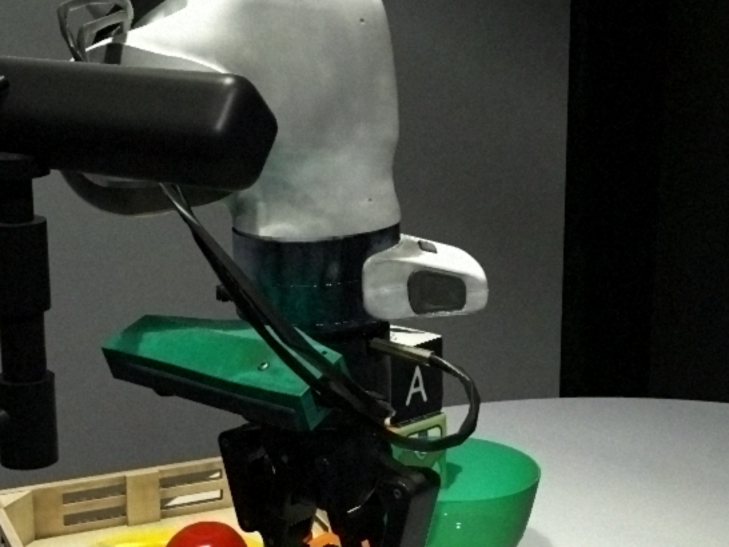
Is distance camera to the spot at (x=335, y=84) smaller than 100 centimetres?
Yes
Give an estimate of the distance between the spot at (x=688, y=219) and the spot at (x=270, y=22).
166 centimetres
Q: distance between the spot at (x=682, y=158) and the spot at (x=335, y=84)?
165 centimetres
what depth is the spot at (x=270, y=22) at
68 centimetres
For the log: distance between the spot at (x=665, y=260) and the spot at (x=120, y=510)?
95 centimetres
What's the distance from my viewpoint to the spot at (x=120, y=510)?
207 centimetres
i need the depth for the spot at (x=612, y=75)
226 centimetres
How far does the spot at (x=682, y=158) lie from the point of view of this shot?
225 centimetres
